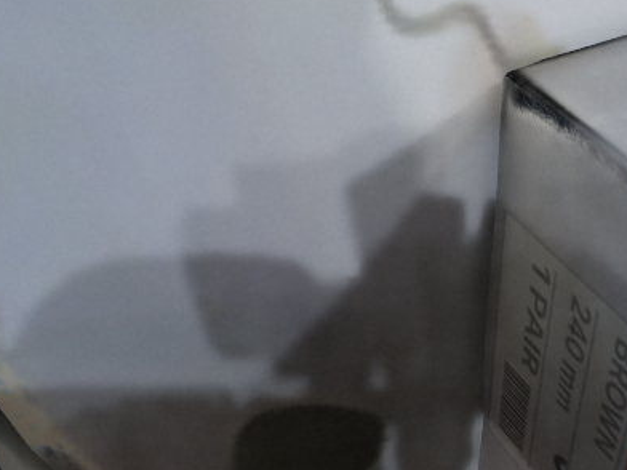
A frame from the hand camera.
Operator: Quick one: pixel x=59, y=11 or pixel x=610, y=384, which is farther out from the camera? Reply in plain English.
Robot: Pixel x=610, y=384 lies farther out.
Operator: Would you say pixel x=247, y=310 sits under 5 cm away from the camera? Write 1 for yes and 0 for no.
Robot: 0
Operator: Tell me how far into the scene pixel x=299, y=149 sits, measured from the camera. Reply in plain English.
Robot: Around 9.9 cm.
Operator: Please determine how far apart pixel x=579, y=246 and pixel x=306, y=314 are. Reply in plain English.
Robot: About 4.7 cm.
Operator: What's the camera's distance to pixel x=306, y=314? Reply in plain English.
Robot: About 12.2 cm.
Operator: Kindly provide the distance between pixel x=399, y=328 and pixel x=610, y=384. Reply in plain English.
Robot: Roughly 3.9 cm in a straight line.
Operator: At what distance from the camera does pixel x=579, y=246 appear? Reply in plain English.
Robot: Roughly 10.3 cm.
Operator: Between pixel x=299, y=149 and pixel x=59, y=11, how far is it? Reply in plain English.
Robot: Somewhere around 3.5 cm.
